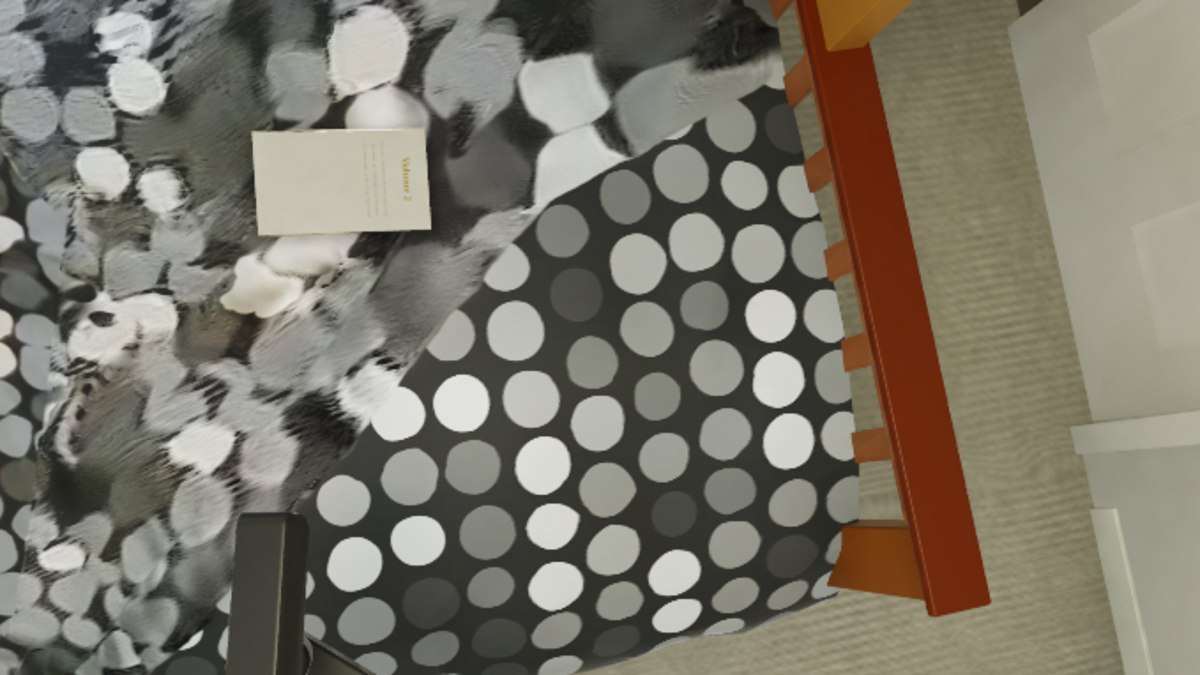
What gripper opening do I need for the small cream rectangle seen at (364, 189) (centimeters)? about 10.6 centimetres
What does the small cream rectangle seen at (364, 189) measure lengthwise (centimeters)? about 17.3 centimetres
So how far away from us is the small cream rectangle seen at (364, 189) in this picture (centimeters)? about 108.2 centimetres
